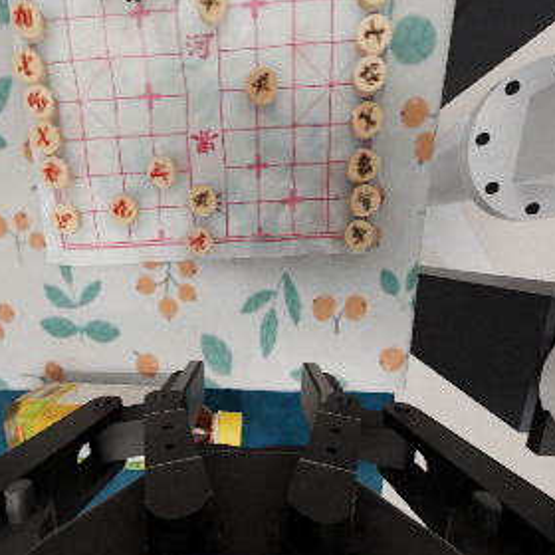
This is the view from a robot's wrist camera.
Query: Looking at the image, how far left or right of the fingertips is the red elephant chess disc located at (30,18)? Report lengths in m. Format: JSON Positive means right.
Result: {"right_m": -0.172}
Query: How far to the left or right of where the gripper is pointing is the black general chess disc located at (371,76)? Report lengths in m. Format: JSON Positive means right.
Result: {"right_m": 0.089}
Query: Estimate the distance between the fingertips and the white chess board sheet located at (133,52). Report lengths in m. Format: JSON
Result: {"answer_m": 0.278}
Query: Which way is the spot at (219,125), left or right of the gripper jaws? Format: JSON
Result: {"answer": "left"}
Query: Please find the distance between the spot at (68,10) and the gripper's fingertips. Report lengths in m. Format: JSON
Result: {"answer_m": 0.322}
